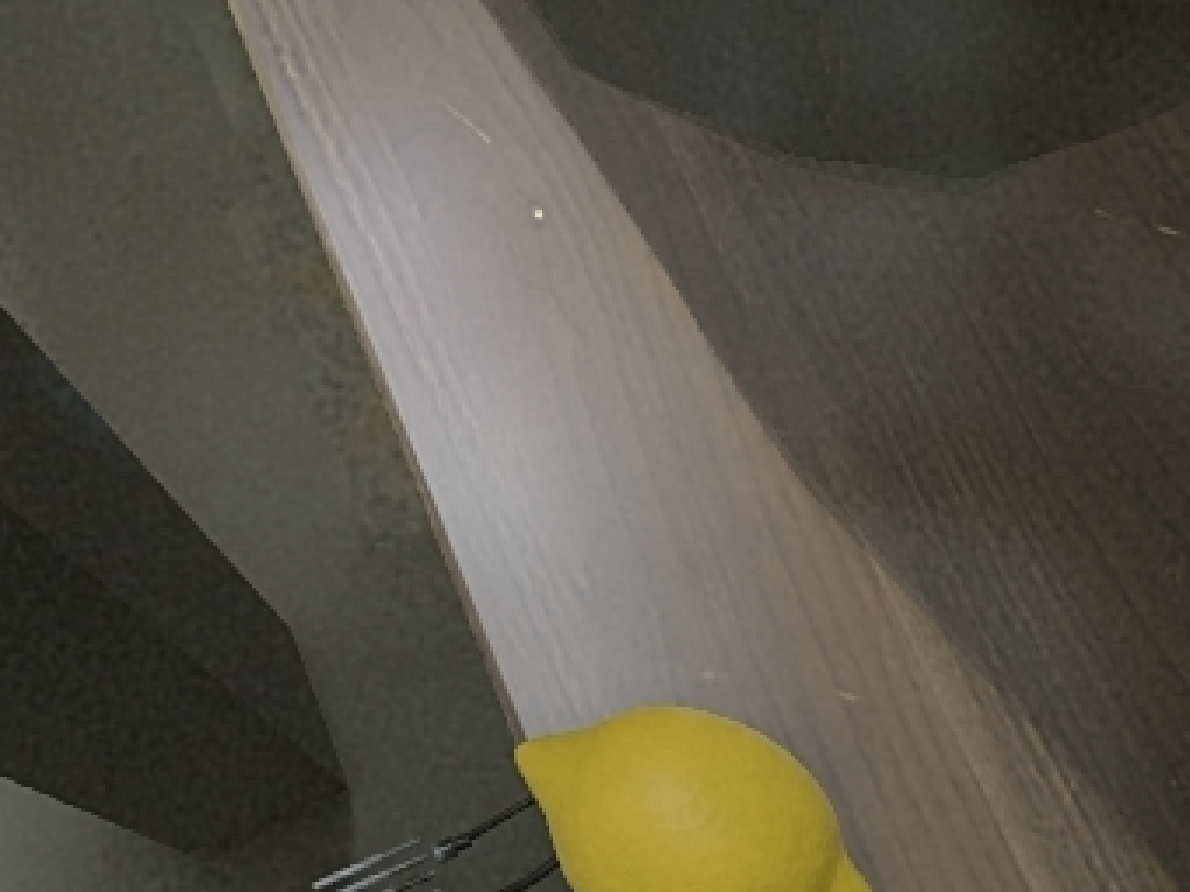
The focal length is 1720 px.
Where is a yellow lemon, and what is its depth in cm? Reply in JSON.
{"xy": [642, 809], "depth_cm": 40.9}
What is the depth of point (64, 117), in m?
1.606
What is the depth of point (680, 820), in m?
0.405
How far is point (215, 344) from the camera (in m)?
1.505
